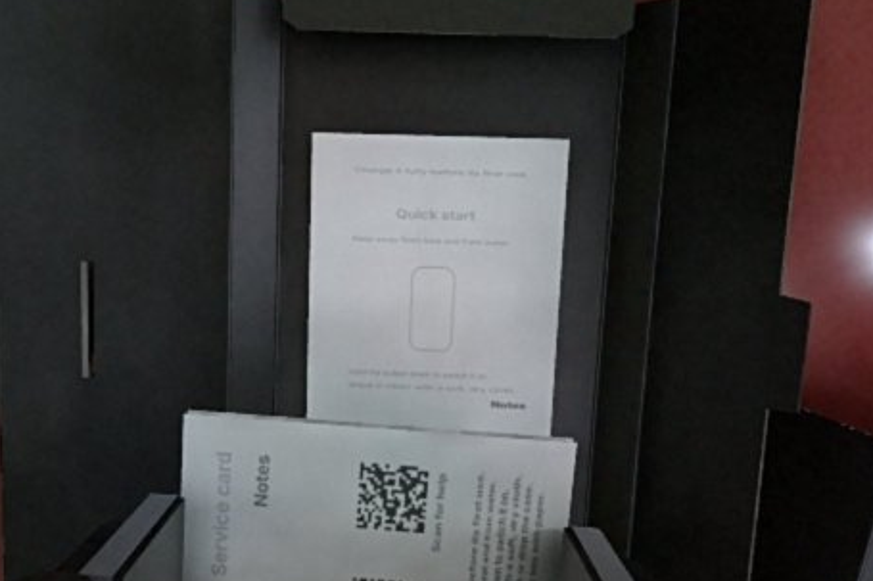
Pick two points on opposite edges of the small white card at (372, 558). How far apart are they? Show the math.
Actual size ≈ 6.9 cm
Opposite edges: (184, 545), (557, 572)
Size in the image = √((557 - 184)² + (572 - 545)²) = 374 px
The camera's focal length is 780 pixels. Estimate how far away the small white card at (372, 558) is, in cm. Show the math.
Distance = focal length · actual size / size in the image = 780 · 6.9 / 374 = 14.4 cm
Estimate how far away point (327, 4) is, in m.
0.202
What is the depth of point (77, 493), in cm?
19.2
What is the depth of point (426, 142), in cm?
21.6
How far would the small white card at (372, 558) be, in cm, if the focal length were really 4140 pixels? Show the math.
Distance = focal length · actual size / size in the image = 4140 · 6.9 / 374 = 76.4 cm
